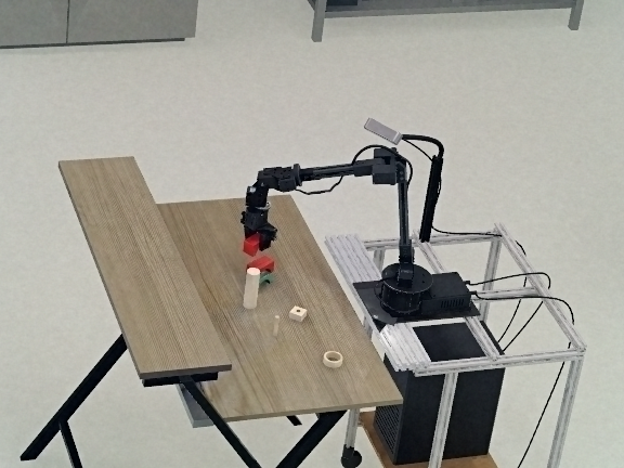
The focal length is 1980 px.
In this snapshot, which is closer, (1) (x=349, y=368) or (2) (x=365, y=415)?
(1) (x=349, y=368)

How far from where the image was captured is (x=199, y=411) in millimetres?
3993

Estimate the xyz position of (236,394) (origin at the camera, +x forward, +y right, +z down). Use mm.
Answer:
(4047, -154, 329)

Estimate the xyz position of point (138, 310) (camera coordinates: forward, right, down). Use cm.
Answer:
(402.5, -35.3, 15.5)

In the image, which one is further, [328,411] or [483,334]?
[483,334]

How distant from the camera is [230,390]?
13.308ft

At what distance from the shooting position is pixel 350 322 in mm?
4308

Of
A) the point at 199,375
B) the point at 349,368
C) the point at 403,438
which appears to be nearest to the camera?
the point at 199,375

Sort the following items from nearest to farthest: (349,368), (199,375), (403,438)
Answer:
(199,375) → (349,368) → (403,438)

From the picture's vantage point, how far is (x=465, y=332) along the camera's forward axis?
4.758 m

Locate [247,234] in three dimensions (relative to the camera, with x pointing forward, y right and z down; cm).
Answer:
(431.0, -14.0, 0.1)

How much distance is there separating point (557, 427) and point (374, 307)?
514 mm

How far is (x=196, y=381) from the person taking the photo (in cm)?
390.5

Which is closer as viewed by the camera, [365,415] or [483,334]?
[483,334]

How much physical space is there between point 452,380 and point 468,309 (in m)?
0.185

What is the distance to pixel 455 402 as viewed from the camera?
4.716 m

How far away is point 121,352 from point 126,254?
66.8 cm

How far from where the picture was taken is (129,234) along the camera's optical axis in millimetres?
4256

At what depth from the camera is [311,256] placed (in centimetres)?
451.0

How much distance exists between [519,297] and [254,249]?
24.29 inches

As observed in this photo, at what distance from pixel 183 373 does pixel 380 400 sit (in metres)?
0.449

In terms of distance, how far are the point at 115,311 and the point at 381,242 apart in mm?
850

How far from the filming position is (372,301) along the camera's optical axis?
4386 millimetres
